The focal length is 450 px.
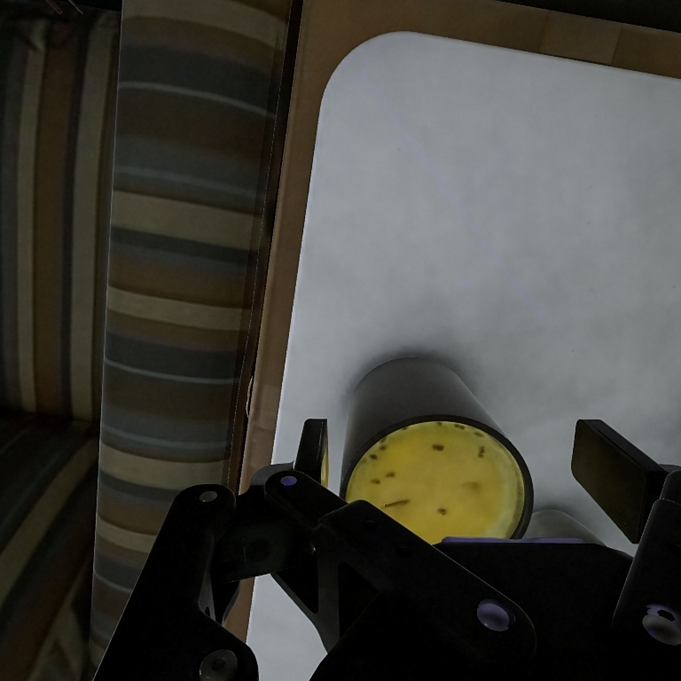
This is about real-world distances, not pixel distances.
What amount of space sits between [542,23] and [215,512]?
0.335m

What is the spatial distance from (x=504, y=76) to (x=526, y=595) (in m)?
0.267

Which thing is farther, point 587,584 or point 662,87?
point 662,87

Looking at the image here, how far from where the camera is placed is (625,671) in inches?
2.56

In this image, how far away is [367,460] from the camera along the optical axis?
20.6 centimetres

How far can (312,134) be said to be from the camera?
0.974ft

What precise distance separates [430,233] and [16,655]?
18.76 inches

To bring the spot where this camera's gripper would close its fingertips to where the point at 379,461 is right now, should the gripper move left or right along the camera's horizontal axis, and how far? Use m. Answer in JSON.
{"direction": "left", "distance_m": 0.020}

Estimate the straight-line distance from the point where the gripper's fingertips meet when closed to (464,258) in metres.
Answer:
0.142

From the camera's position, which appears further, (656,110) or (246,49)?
(246,49)

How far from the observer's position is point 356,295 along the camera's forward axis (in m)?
0.285

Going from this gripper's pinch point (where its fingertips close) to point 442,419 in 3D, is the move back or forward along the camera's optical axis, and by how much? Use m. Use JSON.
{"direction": "forward", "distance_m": 0.025}

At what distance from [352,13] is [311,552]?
308mm

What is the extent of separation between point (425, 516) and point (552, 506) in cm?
15.6

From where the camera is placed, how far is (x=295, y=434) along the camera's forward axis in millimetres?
310

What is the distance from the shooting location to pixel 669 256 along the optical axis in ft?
0.901

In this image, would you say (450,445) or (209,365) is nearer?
(450,445)

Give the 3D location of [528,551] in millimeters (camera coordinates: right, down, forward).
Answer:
(37, 42, 89)

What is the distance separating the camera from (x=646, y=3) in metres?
0.323

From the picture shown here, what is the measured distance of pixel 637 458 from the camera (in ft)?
0.408

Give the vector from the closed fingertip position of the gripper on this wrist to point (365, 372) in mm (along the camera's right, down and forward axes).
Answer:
(-21, -11, 129)

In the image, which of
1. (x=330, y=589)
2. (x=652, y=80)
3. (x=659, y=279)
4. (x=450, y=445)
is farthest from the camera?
(x=659, y=279)

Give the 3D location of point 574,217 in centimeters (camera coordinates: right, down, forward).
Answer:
(14.1, -7.4, 27.0)

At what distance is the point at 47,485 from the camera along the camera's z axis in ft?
1.573

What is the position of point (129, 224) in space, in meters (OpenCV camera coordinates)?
(-0.154, -0.084, 0.328)

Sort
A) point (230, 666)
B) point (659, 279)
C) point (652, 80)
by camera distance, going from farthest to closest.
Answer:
point (659, 279) → point (652, 80) → point (230, 666)

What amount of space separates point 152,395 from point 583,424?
0.306 metres
